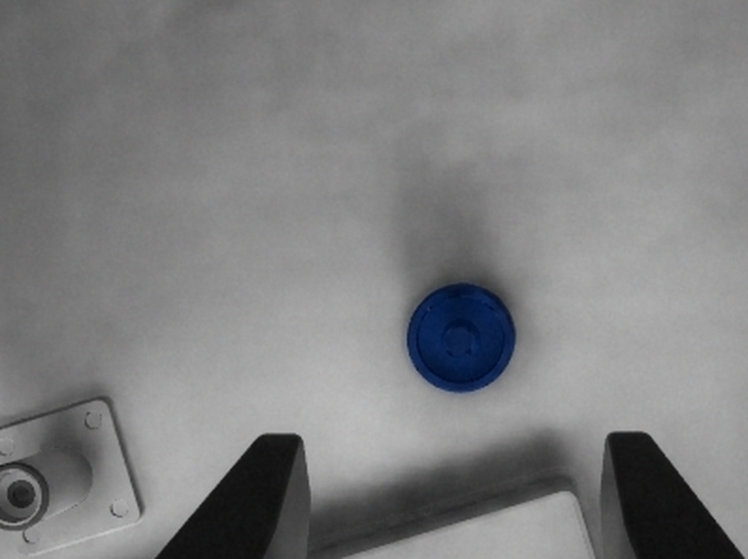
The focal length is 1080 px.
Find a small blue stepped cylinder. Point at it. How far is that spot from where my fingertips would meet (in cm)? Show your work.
Where the fingertips would meet: pixel (455, 468), depth ~ 10.9 cm
Small blue stepped cylinder: pixel (479, 328), depth ~ 13.4 cm
Ahead = object depth - fingertip depth = 13.4 - 10.9 = 2.5 cm
Right of the fingertips ~ 0.2 cm
Down from the fingertips ~ -1.3 cm
Straight-line distance = sqrt(ahead**2 + right**2 + down**2) = sqrt(2.5**2 + 0.2**2 + (-1.3)**2) = 2.8 cm
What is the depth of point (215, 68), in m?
0.148
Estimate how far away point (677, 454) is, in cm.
14.7
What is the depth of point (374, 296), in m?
0.148
